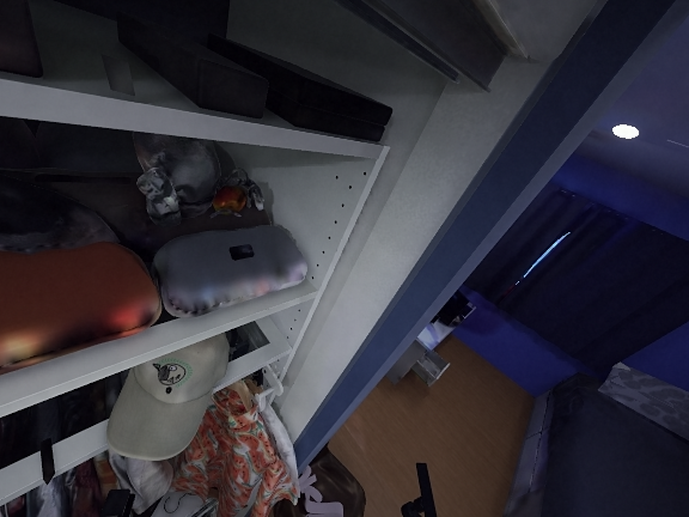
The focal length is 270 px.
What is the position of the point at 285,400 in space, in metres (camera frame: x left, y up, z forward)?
(0.181, -0.410, 0.758)

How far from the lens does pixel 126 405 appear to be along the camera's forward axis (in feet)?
1.240

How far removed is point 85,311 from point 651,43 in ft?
2.074

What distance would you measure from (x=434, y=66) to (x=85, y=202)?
0.432 meters

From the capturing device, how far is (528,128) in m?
0.309

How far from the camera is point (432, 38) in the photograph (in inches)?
8.40

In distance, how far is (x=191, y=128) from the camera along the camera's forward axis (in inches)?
7.37

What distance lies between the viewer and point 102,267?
11.39 inches

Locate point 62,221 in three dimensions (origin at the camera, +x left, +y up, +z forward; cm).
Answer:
(31.6, 4.1, 26.0)

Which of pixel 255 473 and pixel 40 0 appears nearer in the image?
pixel 40 0

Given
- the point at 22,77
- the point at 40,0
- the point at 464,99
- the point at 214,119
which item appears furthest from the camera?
the point at 40,0

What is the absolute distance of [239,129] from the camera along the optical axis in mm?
214

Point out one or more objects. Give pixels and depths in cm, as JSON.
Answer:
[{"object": "dark grey clothes", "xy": [29, 212], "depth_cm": 23.6}, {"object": "long black box", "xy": [163, 52], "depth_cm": 21.6}, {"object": "grey pack", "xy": [223, 279], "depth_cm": 38.7}]

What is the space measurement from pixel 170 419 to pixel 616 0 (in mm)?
698

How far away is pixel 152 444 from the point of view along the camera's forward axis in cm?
35.4

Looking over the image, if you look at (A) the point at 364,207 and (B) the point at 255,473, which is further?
(B) the point at 255,473

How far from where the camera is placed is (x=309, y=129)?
277mm

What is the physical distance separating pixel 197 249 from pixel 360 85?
36.3 centimetres
